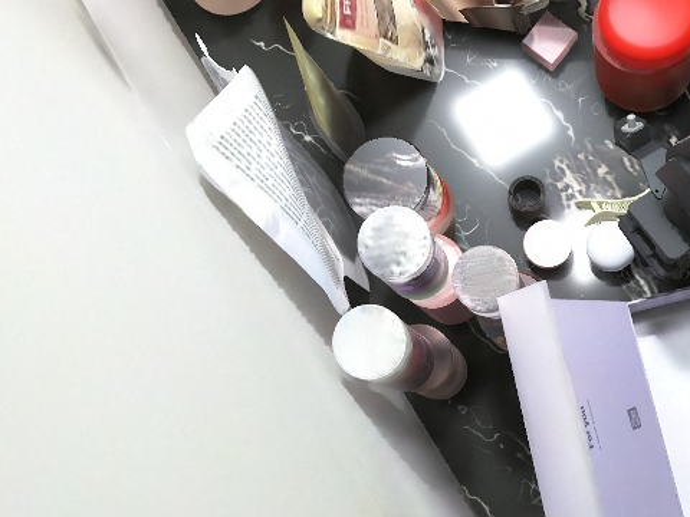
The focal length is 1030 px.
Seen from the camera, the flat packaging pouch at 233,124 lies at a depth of 81 cm.
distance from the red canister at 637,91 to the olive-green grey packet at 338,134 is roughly 31 cm
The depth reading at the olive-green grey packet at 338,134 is 107 cm.
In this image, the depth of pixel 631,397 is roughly 97 cm.
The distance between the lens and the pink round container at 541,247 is 108 cm.
